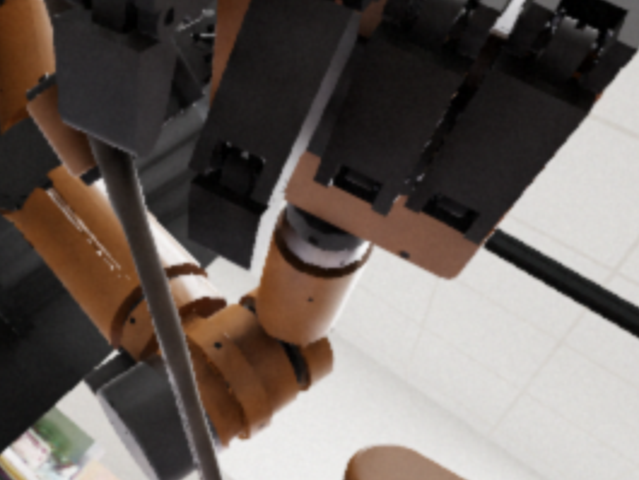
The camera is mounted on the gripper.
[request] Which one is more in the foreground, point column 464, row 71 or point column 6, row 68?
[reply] point column 464, row 71
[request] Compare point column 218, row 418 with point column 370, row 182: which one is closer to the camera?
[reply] point column 370, row 182
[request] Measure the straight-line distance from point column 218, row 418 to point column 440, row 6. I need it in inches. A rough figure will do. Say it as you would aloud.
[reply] eleven inches
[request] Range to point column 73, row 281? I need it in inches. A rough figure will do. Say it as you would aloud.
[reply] eighteen inches
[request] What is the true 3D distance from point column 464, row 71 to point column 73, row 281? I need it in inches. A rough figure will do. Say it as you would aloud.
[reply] fourteen inches
